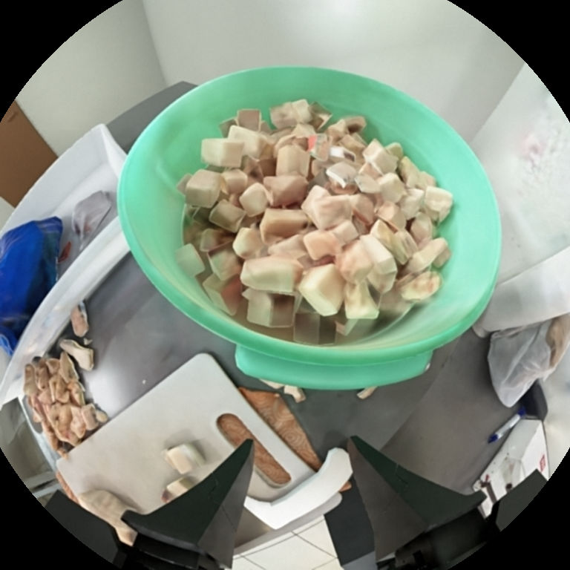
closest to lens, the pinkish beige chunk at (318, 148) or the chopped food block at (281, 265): the chopped food block
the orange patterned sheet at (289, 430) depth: 192 millimetres
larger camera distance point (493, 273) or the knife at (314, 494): the knife at (314, 494)
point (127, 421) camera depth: 179 millimetres
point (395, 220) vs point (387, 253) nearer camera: point (387, 253)
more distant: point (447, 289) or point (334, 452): point (334, 452)
